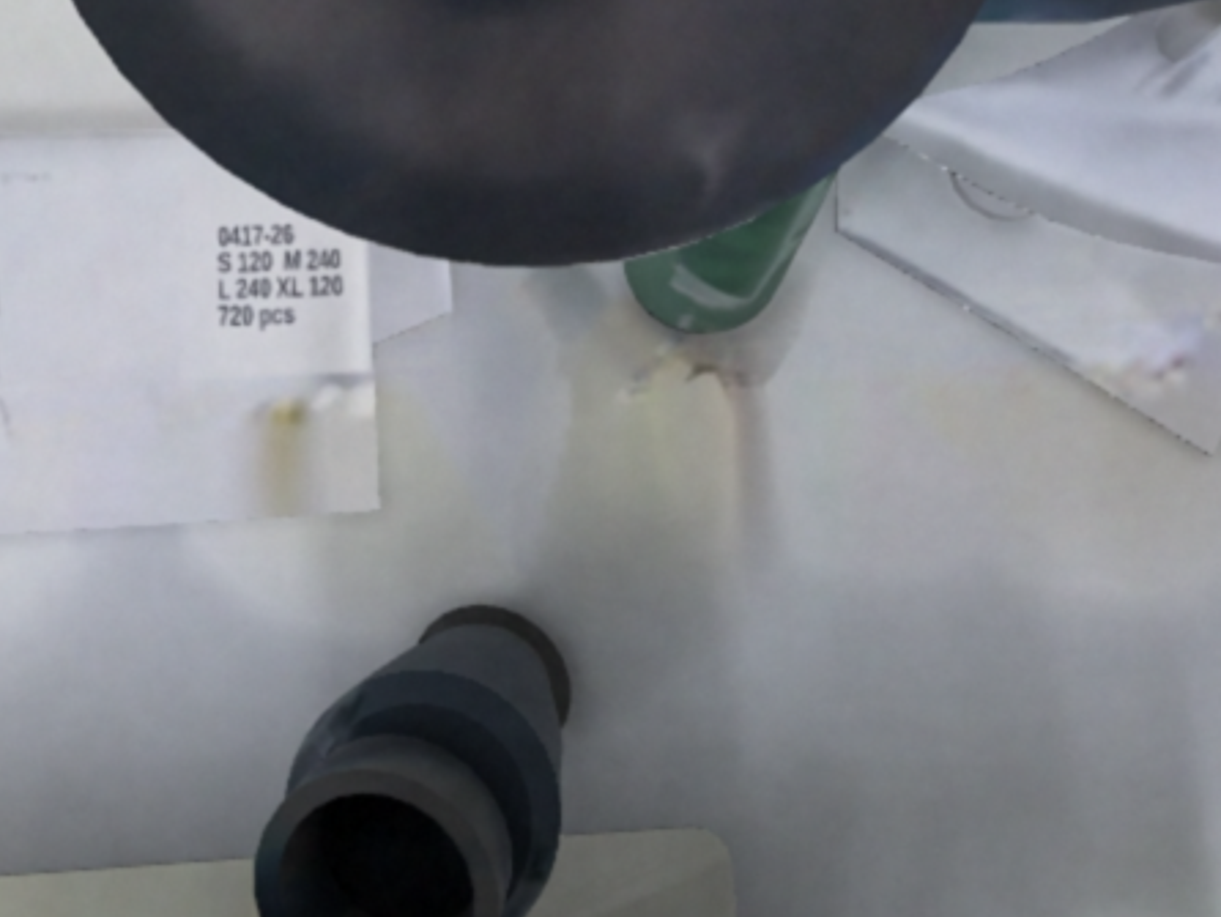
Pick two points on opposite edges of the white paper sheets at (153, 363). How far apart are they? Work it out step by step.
True size ≈ 13.3 cm
Endpoints: (152, 525), (155, 129)
Size in the image = √((155 - 152)² + (525 - 129)²) = 396 px
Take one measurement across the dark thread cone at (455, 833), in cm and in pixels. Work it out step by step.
True size ≈ 3.7 cm
Endpoints: (317, 720), (536, 900)
Size in the image = √((536 - 317)² + (900 - 720)²) = 283 px
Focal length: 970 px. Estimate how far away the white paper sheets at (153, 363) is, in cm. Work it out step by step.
Depth = focal length · true size / size in the image = 970 · 13.3 / 396 = 32.6 cm
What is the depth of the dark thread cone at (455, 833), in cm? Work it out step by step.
Depth = focal length · true size / size in the image = 970 · 3.7 / 283 = 12.7 cm
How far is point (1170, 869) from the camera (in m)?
0.302
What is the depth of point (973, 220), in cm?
32.9
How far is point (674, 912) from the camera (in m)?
0.294
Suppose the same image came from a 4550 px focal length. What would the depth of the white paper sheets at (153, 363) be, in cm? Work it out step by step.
Depth = focal length · true size / size in the image = 4550 · 13.3 / 396 = 152.8 cm
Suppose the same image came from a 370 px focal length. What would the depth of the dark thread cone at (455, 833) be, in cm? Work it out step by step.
Depth = focal length · true size / size in the image = 370 · 3.7 / 283 = 4.8 cm
